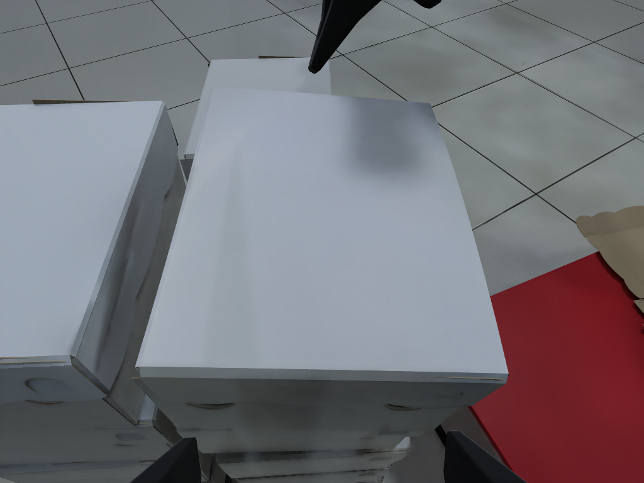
Work out how far the point at [481, 254] is from the camera's viewpoint. Use mm.
Approx. 852 mm
Report the depth value at the point at [420, 56]. Use mm.
Approx. 1390 mm
What's the camera's distance to the point at [187, 73] in mm?
Approx. 1321 mm
What is the depth value of the point at [610, 458] in mm?
Approx. 411 mm
From the viewpoint of this shot, is the point at [466, 159] under 400 mm away? Write 1 for yes and 0 for no.
0
Is it the point at [502, 33] or the point at [480, 189] that's closer to the camera?
The point at [480, 189]
Compute the norm of the vector from the point at [466, 159] to the point at [187, 73]. Use mm.
Approx. 906 mm
